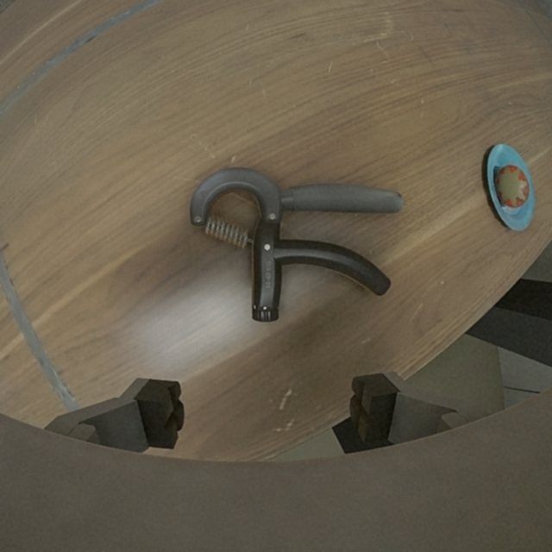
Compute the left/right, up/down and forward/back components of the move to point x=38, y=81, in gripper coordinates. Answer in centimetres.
24.3 cm left, 23.9 cm up, 11.3 cm forward
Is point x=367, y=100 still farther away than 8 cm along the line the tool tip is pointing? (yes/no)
Yes
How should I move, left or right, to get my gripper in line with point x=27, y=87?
Left
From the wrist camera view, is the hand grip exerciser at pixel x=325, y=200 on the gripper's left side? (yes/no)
No
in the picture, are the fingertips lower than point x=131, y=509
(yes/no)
No
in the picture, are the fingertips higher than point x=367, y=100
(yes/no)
No
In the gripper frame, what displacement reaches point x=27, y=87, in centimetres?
26.0 cm left, 23.7 cm up, 11.2 cm forward
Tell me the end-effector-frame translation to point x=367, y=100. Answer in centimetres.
9.3 cm right, 18.6 cm up, 12.8 cm forward
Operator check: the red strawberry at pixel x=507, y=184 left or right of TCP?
Right
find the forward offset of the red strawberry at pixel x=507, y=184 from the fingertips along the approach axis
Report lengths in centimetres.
10.7 cm
